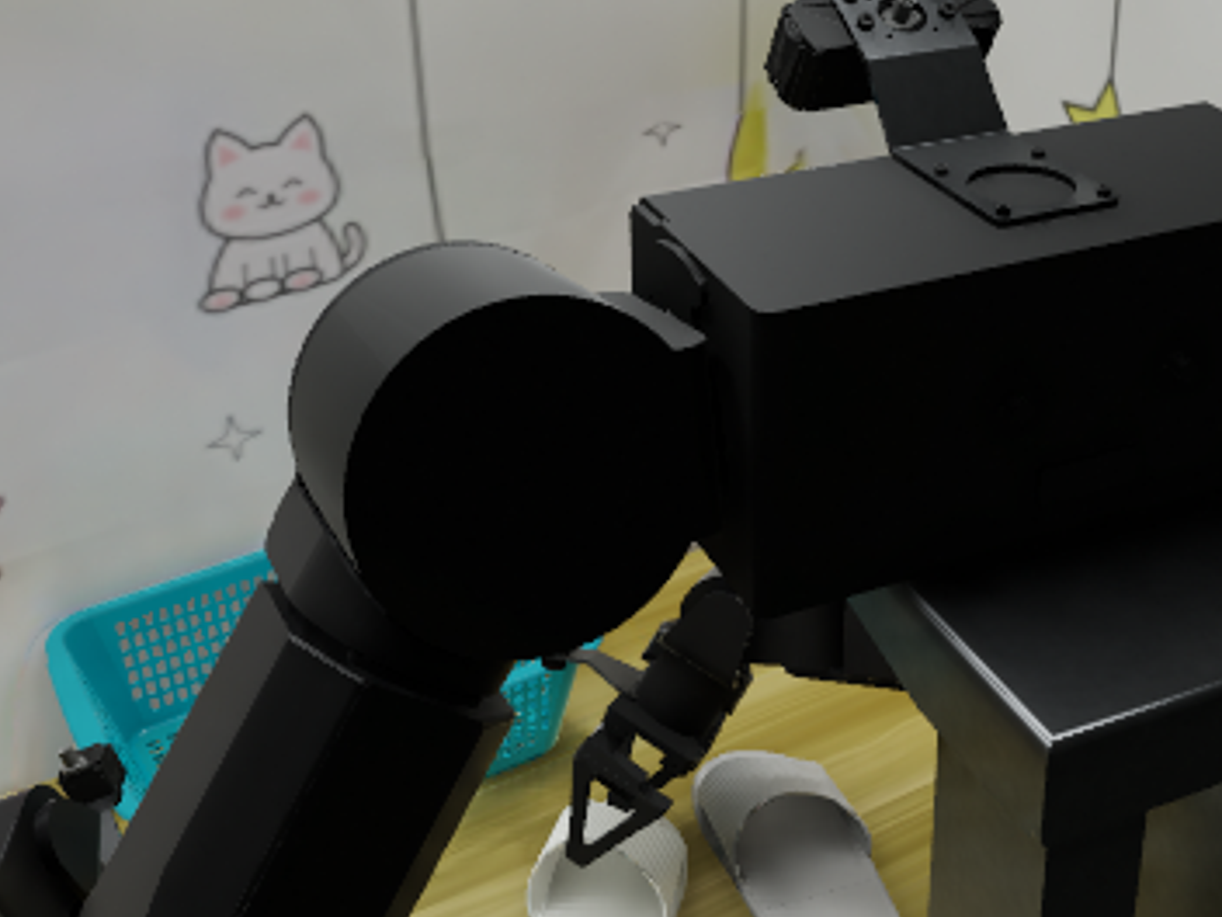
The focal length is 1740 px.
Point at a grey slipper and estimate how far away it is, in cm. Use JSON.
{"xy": [786, 824], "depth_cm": 122.7}
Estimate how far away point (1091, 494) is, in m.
0.640
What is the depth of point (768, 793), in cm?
118.7
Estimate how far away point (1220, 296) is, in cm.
63.0
